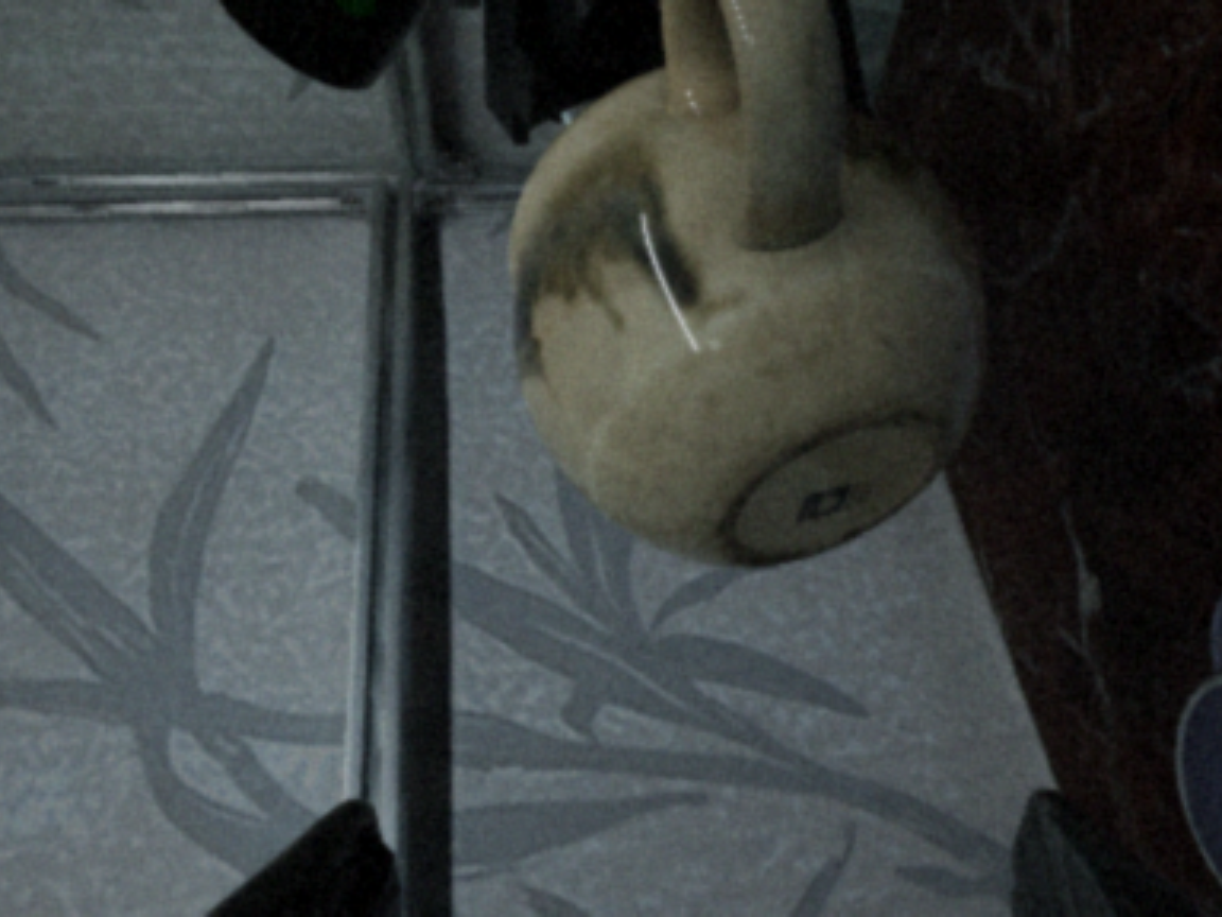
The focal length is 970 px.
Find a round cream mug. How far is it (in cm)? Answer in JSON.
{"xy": [790, 294], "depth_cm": 16.8}
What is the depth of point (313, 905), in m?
0.087
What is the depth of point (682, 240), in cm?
17.1
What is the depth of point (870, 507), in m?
0.210
